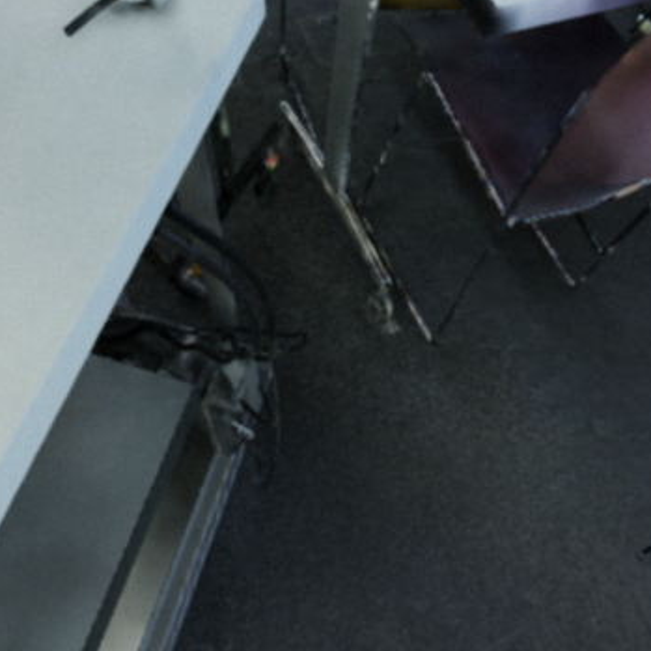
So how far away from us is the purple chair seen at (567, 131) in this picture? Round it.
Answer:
62 cm.
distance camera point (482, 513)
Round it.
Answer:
92 cm.
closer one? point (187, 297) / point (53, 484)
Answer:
Point (53, 484).
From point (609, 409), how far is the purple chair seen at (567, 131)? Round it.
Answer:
78 cm.
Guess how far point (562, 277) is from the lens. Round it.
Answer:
127 cm.
